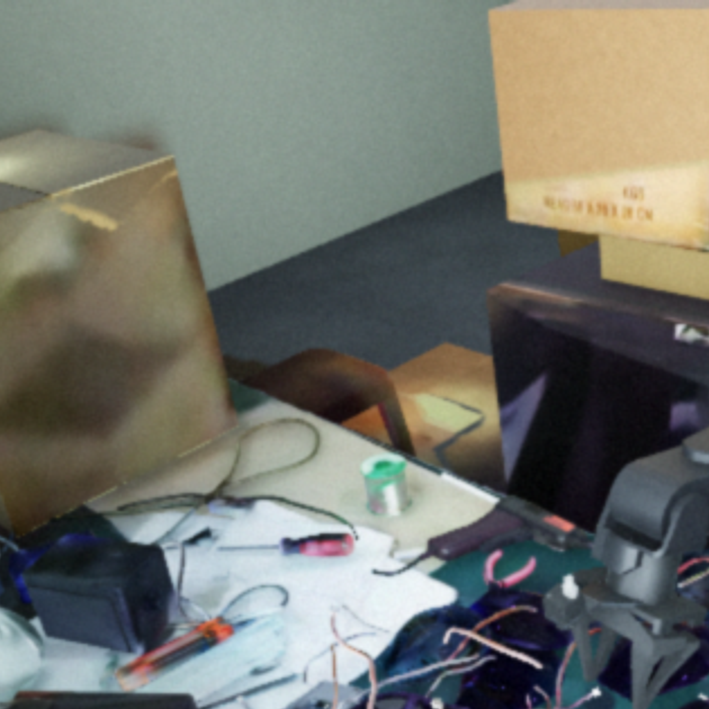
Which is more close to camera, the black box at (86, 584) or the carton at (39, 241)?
The black box.
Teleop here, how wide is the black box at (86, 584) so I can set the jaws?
0.12m.
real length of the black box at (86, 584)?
0.17m.
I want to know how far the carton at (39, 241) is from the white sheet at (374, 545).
0.54m.
